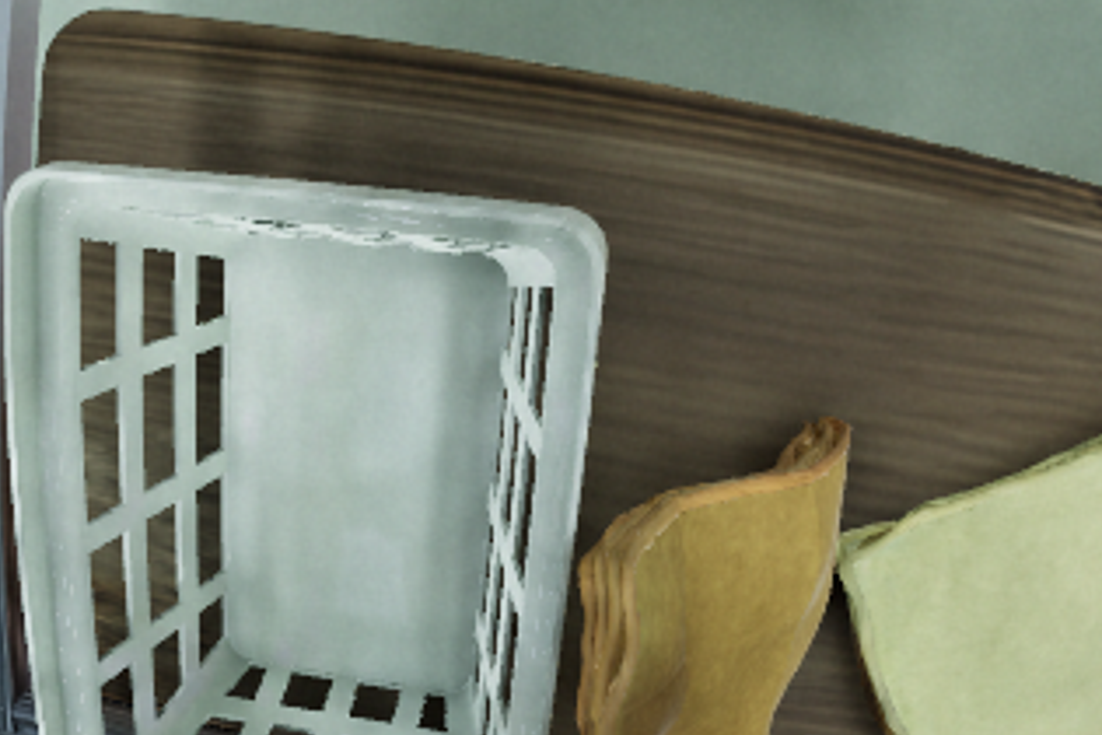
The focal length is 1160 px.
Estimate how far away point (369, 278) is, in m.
0.246
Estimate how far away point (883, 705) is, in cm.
24.5
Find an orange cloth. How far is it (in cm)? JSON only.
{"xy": [743, 586], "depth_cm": 20.2}
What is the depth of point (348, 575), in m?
0.269
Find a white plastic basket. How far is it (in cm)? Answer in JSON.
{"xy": [351, 593], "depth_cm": 27.0}
